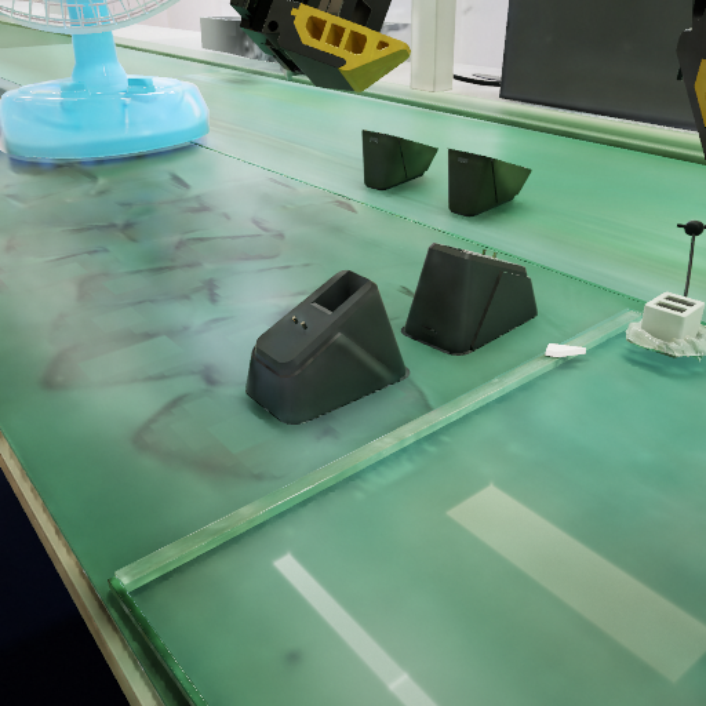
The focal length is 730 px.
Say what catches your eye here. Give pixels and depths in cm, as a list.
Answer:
- blue desk fan (109, 108): 70.7 cm
- dock (477, 287): 33.9 cm

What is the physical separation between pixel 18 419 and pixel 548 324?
248 millimetres

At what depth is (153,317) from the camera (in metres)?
0.388

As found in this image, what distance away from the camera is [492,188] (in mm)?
547

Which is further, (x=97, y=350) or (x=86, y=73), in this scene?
(x=86, y=73)

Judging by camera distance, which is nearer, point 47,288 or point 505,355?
point 505,355

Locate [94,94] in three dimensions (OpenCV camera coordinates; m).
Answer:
(-0.253, -0.253, 0.714)

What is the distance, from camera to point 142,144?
0.726 m

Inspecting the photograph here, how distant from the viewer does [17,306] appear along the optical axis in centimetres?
40.7

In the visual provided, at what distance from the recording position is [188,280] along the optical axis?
432 mm

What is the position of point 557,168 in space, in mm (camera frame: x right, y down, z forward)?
(190, -171, 678)

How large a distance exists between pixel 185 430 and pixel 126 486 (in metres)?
0.037

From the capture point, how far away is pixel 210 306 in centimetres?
39.8

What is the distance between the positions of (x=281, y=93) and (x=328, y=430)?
3.034 ft

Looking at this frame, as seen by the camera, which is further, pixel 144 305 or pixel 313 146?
pixel 313 146

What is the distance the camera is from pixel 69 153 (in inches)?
27.99

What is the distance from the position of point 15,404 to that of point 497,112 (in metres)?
0.731

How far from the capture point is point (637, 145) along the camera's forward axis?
2.404ft
